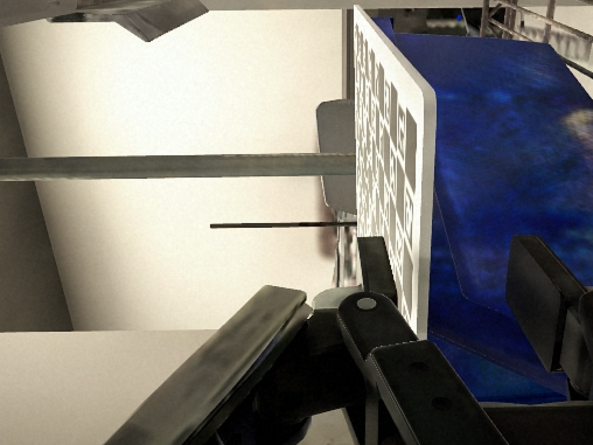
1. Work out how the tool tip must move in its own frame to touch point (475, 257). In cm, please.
2.6 right, 2.6 down and 6.3 forward
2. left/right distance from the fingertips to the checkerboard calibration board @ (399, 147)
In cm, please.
1.1 left
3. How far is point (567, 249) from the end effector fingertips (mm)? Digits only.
100
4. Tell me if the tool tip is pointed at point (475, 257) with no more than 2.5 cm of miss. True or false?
false
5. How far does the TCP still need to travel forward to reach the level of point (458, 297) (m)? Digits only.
0.033
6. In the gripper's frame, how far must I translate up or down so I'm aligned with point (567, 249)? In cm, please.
2.6 down
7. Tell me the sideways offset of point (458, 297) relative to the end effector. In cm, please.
1.3 right
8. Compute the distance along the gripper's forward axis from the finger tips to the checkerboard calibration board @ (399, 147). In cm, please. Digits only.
2.7
